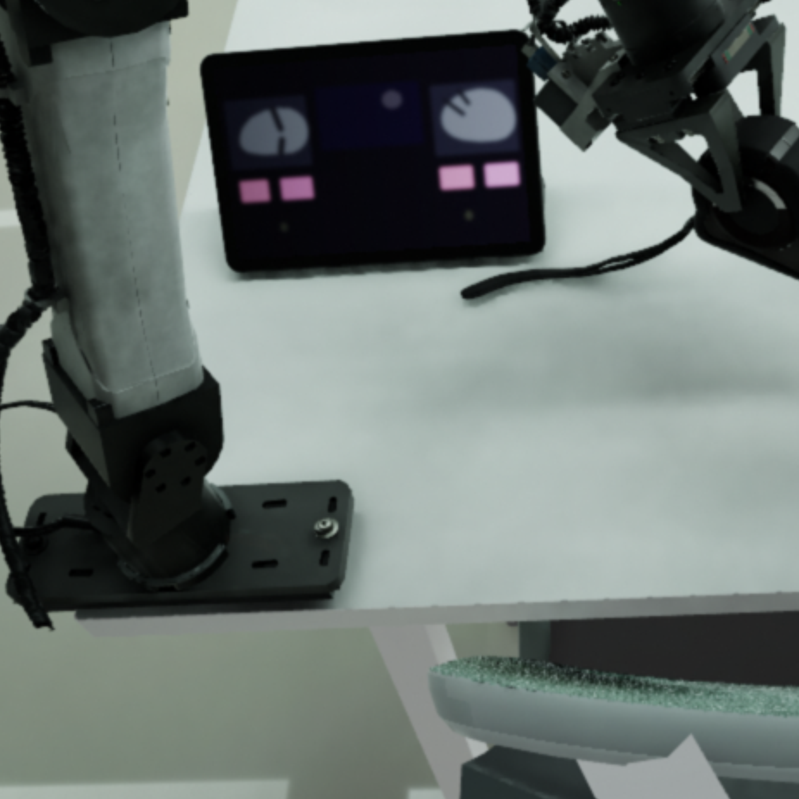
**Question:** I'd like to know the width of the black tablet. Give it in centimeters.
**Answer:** 15

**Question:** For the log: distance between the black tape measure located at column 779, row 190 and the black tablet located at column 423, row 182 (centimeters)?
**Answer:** 26

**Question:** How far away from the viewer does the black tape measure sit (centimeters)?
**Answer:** 65

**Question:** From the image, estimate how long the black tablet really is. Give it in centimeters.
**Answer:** 23

